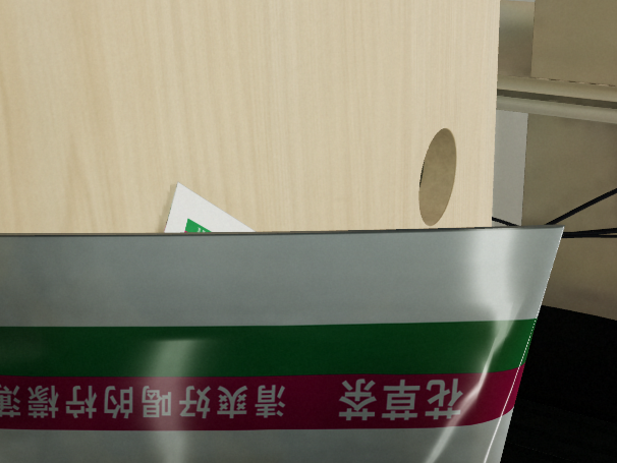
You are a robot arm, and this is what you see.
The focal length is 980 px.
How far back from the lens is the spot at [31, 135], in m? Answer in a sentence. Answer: The spot at [31, 135] lies at roughly 0.240 m from the camera.
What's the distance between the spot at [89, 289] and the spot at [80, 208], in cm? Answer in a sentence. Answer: A straight line from the spot at [89, 289] to the spot at [80, 208] would be 19.7 cm long.
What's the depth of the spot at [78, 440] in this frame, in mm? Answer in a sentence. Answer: The estimated depth of the spot at [78, 440] from the camera is 75 mm.
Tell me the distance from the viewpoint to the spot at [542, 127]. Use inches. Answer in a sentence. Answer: The spot at [542, 127] appears at a camera distance of 71.7 in.
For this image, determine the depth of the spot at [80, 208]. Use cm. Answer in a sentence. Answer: Seen from the camera, the spot at [80, 208] lies at a depth of 26.2 cm.
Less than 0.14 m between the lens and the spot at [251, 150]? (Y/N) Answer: N
